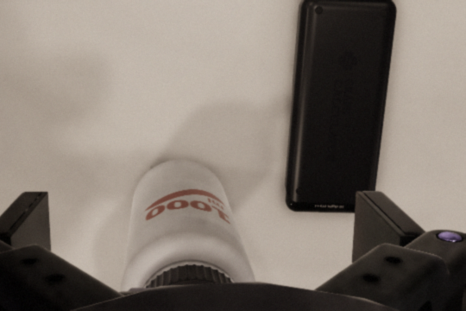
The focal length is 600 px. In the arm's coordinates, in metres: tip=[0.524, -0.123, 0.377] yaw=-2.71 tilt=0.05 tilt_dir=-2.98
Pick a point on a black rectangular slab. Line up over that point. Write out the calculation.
Black rectangular slab: pixel (335, 167)
Going straight down, the gripper lands at: (172, 74)
Error right in the picture: about 0.150 m
Error up in the picture: about -0.085 m
Picture right, in the arm's axes = (cos(yaw), sin(yaw)) = (cos(-2.71), sin(-2.71)) = (-0.908, -0.418)
Picture up, in the arm's axes = (-sin(yaw), cos(yaw)) = (0.418, -0.908)
Move = error right * picture right + error up * picture up = 0.150 * (-0.908, -0.418) + (-0.085) * (0.418, -0.908) = (-0.172, 0.014) m
Target = tip + move = (0.524, -0.123) + (-0.172, 0.014) = (0.352, -0.109) m
Distance to move = sqrt((-0.172)^2 + 0.014^2) = 0.173 m
Already lined up (within 0.02 m)? 0.173 >= 0.02, so no
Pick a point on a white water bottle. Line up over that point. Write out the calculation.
White water bottle: pixel (206, 236)
Going straight down, the gripper lands at: (172, 74)
Error right in the picture: about 0.016 m
Error up in the picture: about -0.081 m
Picture right, in the arm's axes = (cos(yaw), sin(yaw)) = (cos(-2.71), sin(-2.71)) = (-0.908, -0.418)
Picture up, in the arm's axes = (-sin(yaw), cos(yaw)) = (0.418, -0.908)
Move = error right * picture right + error up * picture up = 0.016 * (-0.908, -0.418) + (-0.081) * (0.418, -0.908) = (-0.048, 0.067) m
Target = tip + move = (0.524, -0.123) + (-0.048, 0.067) = (0.476, -0.056) m
Distance to move = sqrt((-0.048)^2 + 0.067^2) = 0.082 m
Already lined up (within 0.02 m)? 0.082 >= 0.02, so no
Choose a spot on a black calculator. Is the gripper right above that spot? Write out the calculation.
Black calculator: pixel (343, 210)
Going straight down, the gripper lands at: (172, 74)
Error right in the picture: about 0.162 m
Error up in the picture: about -0.129 m
Picture right, in the arm's axes = (cos(yaw), sin(yaw)) = (cos(-2.71), sin(-2.71)) = (-0.908, -0.418)
Picture up, in the arm's axes = (-sin(yaw), cos(yaw)) = (0.418, -0.908)
Move = error right * picture right + error up * picture up = 0.162 * (-0.908, -0.418) + (-0.129) * (0.418, -0.908) = (-0.201, 0.049) m
Target = tip + move = (0.524, -0.123) + (-0.201, 0.049) = (0.323, -0.074) m
Distance to move = sqrt((-0.201)^2 + 0.049^2) = 0.207 m
Lined up (within 0.02 m)? 0.207 >= 0.02, so no
